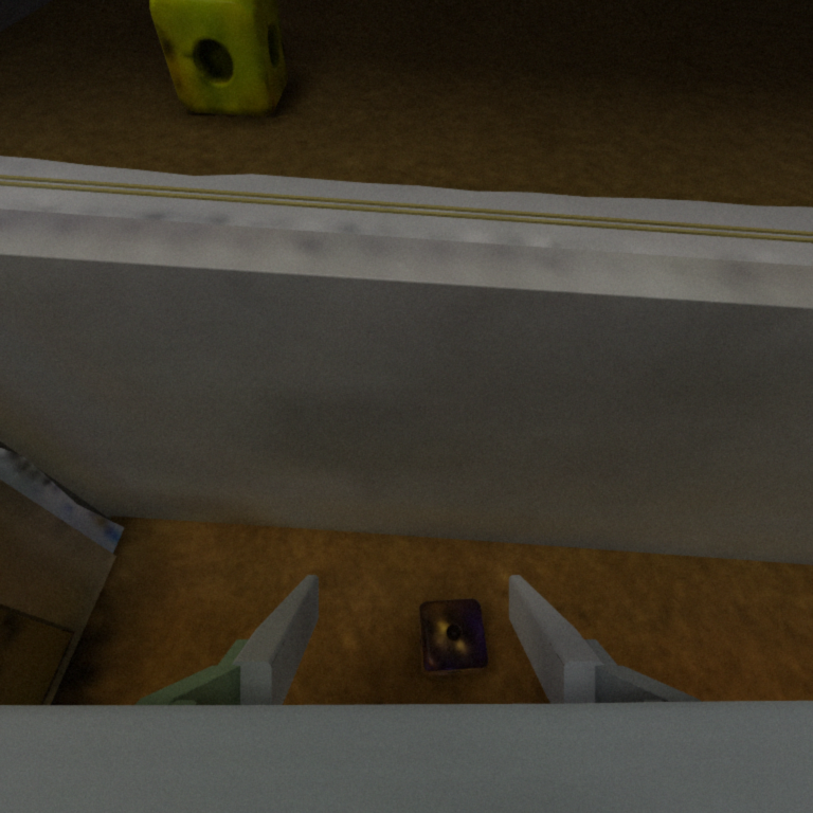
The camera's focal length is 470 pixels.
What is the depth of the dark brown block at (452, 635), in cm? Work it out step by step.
Real span: about 4.3 cm
Opposite edges: (450, 600), (455, 674)
Apparent span = sqrt((455 - 450)^2 + (674 - 600)^2) = 74 px
Depth = focal length * real span / apparent span = 470 * 4.3 / 74 = 27.3 cm
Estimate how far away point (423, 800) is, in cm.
6.9
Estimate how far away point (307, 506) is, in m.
0.301
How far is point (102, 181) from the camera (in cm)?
16.0
